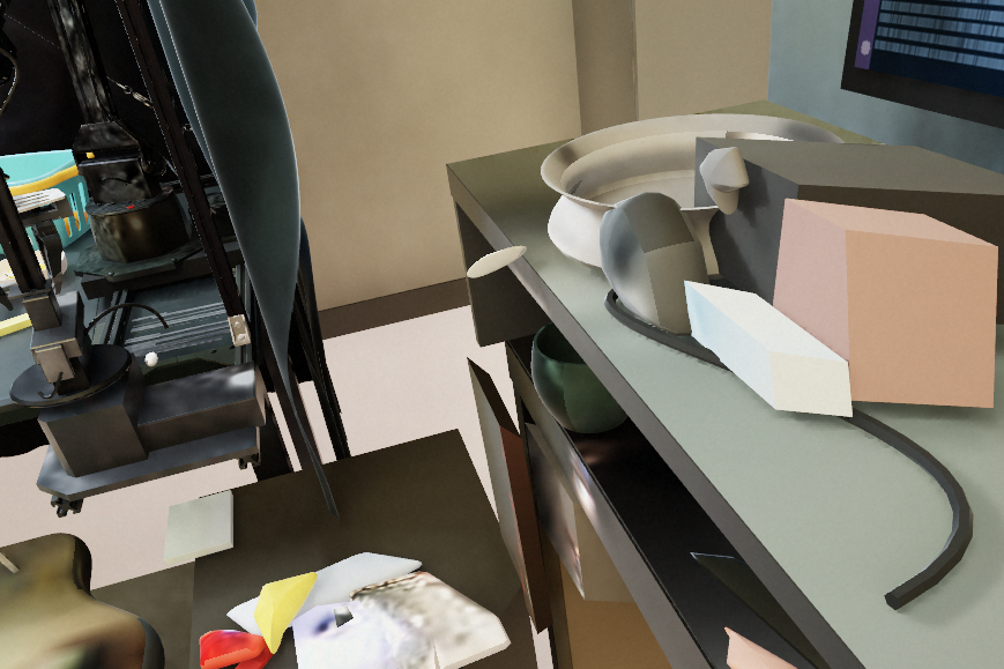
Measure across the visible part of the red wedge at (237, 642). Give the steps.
Real size ≈ 7.2 cm
Opposite edges: (199, 653), (260, 636)
Size in the image = √((260 − 199)² + (653 − 636)²) = 63 px
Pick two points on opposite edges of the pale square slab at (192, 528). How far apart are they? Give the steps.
Real size ≈ 8.9 cm
Opposite edges: (166, 536), (233, 518)
Size in the image = √((233 − 166)² + (536 − 518)²) = 69 px
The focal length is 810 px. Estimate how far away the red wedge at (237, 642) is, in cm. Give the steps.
Distance = focal length × real size / size in the image = 810 × 7.2 / 63 = 92.6 cm
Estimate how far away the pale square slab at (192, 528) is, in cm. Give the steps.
Distance = focal length × real size / size in the image = 810 × 8.9 / 69 = 104.5 cm
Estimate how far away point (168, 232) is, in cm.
118.8
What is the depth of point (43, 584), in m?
1.026
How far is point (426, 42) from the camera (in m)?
2.318
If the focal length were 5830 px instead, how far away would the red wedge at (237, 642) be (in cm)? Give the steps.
Distance = focal length × real size / size in the image = 5830 × 7.2 / 63 = 666.3 cm
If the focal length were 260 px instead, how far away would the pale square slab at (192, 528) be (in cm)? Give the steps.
Distance = focal length × real size / size in the image = 260 × 8.9 / 69 = 33.5 cm
